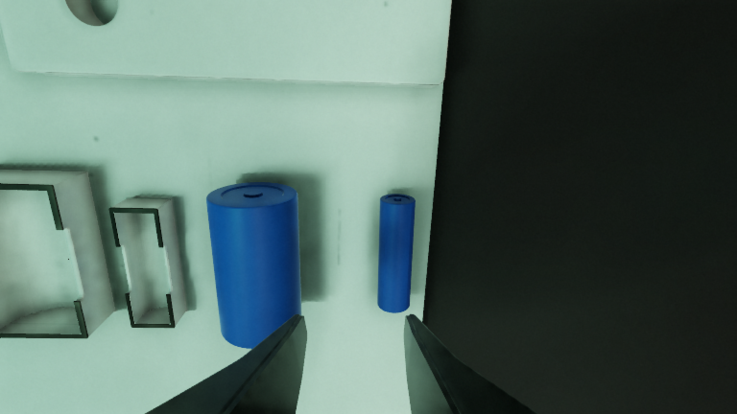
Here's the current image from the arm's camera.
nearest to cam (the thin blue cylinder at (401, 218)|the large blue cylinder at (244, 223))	the large blue cylinder
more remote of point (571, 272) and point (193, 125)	point (571, 272)
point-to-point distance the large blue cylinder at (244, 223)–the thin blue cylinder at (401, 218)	59 mm
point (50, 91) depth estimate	152 mm
